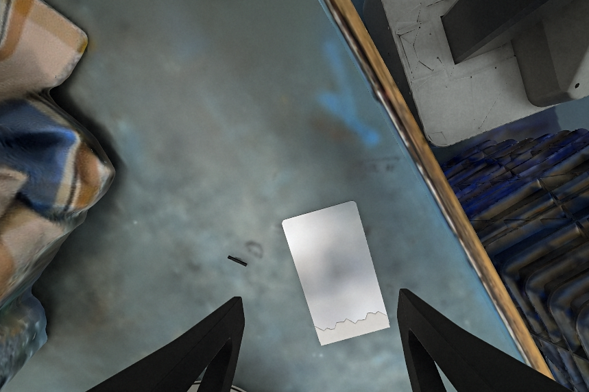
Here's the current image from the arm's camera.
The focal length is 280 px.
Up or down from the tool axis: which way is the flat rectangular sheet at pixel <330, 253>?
down
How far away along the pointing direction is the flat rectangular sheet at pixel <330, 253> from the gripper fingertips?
0.073 m
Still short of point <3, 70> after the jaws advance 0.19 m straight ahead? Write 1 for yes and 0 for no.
0
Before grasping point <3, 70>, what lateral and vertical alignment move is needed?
left by 0.184 m and up by 0.090 m
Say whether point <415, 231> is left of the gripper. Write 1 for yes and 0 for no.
0
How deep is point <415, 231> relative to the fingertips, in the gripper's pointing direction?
0.078 m
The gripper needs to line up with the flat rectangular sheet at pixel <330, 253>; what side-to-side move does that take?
right by 0.005 m
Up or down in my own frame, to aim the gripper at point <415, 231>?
down
